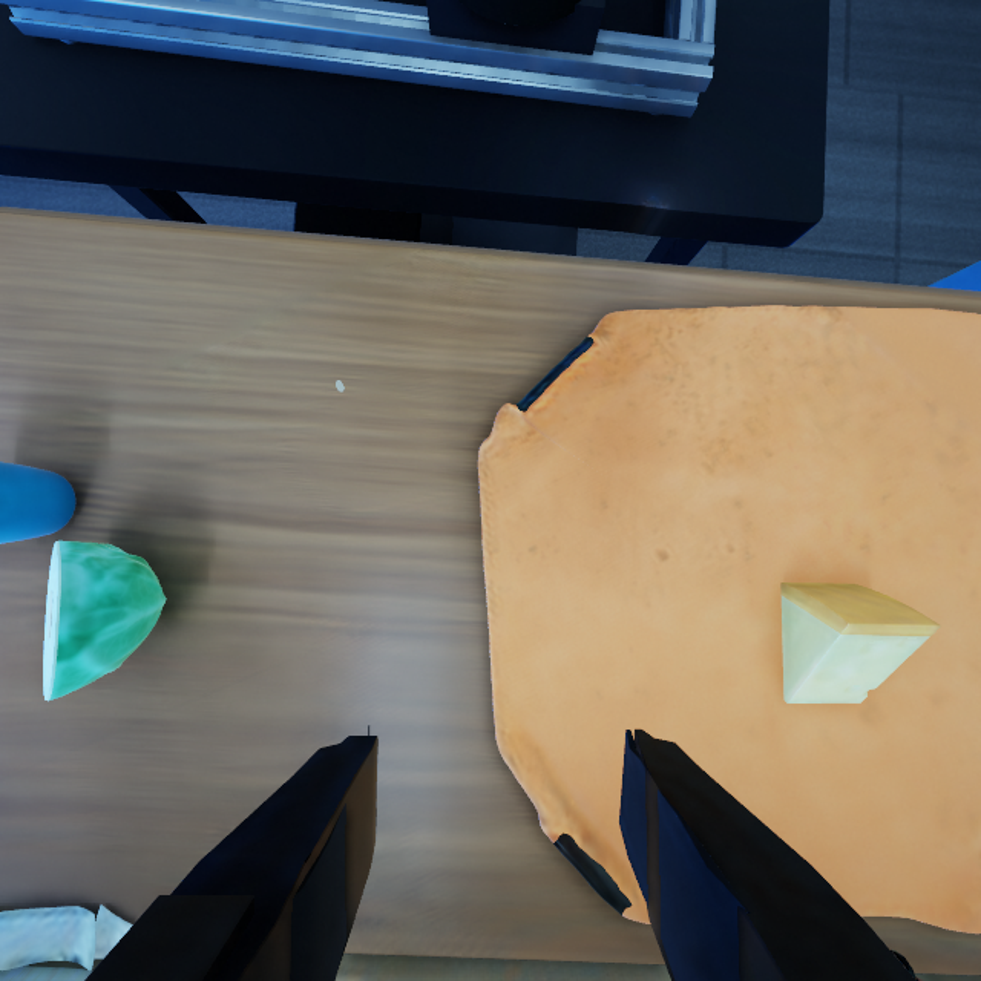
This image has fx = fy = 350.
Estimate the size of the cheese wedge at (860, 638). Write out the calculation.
Real span ≈ 5.7 cm
Opposite edges: (860, 585), (860, 703)
Span in pixels = 703 − 585 = 118 px
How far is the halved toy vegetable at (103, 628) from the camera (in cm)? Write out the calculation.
Real span ≈ 5.1 cm
Opposite edges: (100, 677), (109, 544)
Span in pixels = √((109 − 100)² + (677 − 544)²) = 133 px
Distance = focal length × real span / span in pixels = 350 × 5.1 / 133 = 13.4 cm
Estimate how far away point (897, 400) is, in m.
0.180
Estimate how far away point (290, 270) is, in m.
0.176
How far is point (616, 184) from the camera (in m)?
0.208
